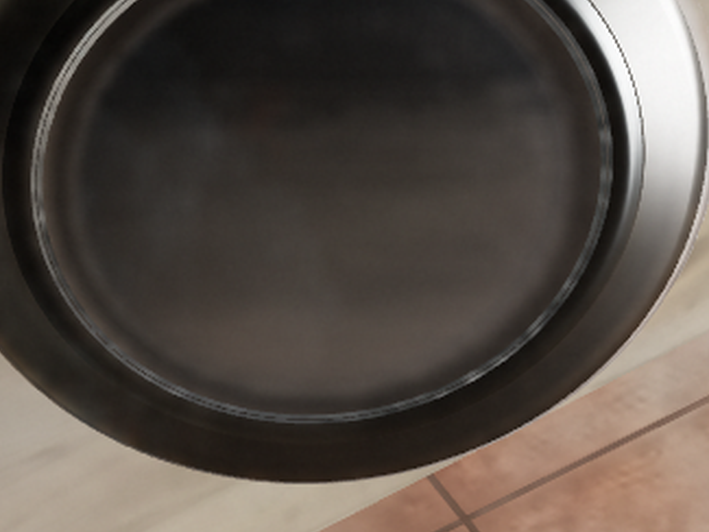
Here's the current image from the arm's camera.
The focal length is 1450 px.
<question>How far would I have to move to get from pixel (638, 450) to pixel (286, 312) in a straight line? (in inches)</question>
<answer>Looks like 59.2 inches.</answer>
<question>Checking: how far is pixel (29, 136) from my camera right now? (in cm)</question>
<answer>Looks like 11.3 centimetres.</answer>
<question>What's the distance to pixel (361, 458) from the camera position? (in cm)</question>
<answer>That's 13.3 centimetres.</answer>
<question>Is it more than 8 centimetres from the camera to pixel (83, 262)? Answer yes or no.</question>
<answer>Yes</answer>
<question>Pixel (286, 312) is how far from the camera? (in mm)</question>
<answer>125 millimetres or so.</answer>
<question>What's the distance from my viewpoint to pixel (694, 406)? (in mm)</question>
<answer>1558 millimetres from the camera.</answer>
